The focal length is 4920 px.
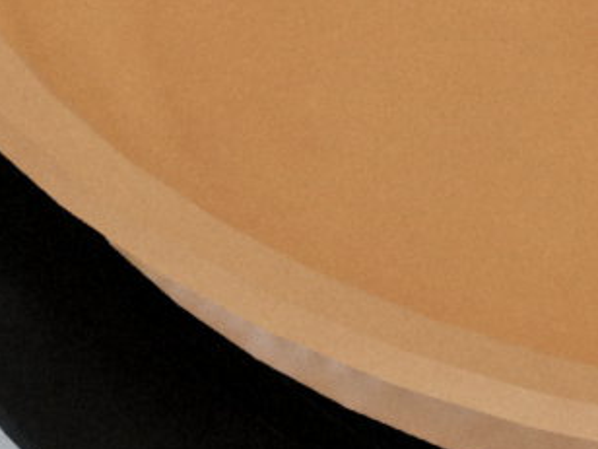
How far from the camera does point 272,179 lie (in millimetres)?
469

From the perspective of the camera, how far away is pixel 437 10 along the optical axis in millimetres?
492

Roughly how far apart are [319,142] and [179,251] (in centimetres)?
6.0

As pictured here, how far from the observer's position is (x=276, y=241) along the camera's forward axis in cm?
46.2

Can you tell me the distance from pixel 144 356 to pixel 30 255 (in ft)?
0.060

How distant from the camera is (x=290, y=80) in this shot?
1.579ft

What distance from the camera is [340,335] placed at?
41.0 cm

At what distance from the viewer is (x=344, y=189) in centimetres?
46.9

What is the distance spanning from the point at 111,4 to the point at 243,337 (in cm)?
5.9

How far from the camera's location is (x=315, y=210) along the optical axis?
18.34 inches

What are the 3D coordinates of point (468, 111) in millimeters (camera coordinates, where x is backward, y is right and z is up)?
(-479, 17, 11)

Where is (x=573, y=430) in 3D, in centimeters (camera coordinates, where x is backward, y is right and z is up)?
(-40.6, 2.3, -1.7)

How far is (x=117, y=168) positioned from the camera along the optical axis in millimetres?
425

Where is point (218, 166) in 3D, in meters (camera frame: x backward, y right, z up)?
(-0.470, -0.008, 0.006)

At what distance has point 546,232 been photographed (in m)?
0.466
